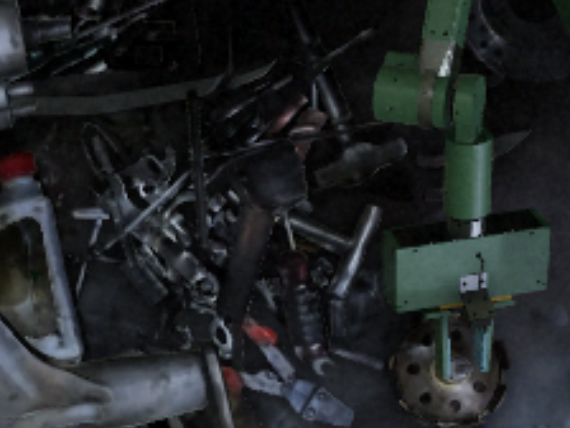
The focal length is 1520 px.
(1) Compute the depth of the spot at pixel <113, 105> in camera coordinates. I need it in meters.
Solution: approximately 1.58 m
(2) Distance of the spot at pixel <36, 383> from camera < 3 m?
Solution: yes
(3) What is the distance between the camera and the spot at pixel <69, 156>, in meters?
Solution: approximately 1.61 m
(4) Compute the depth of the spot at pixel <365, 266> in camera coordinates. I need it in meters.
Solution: approximately 1.65 m
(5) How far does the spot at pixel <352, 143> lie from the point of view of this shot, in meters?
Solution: approximately 1.63 m
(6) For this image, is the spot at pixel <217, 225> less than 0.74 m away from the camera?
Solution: no
